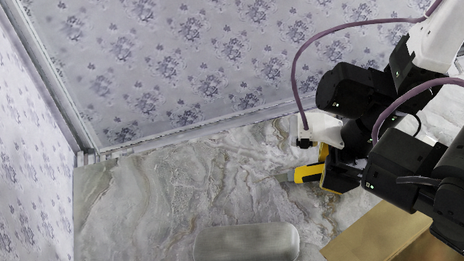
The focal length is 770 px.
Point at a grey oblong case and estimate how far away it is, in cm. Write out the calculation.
Location: (273, 236)
Edge pixels: (193, 250), (299, 242)
Span in pixels = √((299 - 193)² + (250 - 242)²) = 106 px
Physical span ≈ 15.5 cm
Distance = focal length · physical span / span in pixels = 770 · 15.5 / 106 = 112.6 cm
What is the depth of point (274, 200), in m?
1.211
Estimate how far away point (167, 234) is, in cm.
119.5
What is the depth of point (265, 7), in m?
1.295
